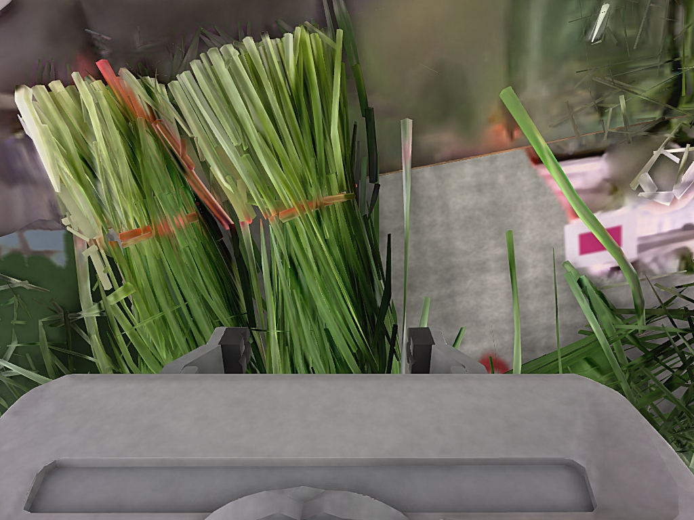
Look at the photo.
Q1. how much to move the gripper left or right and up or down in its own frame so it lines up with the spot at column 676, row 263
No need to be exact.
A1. Right 26 cm, down 1 cm

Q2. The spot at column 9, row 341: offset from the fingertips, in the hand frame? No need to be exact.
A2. Left 27 cm, down 8 cm, forward 12 cm

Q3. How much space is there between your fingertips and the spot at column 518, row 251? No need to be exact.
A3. 19 cm

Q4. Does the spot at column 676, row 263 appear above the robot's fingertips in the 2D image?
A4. Yes

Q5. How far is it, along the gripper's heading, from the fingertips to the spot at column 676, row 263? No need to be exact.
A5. 12 cm

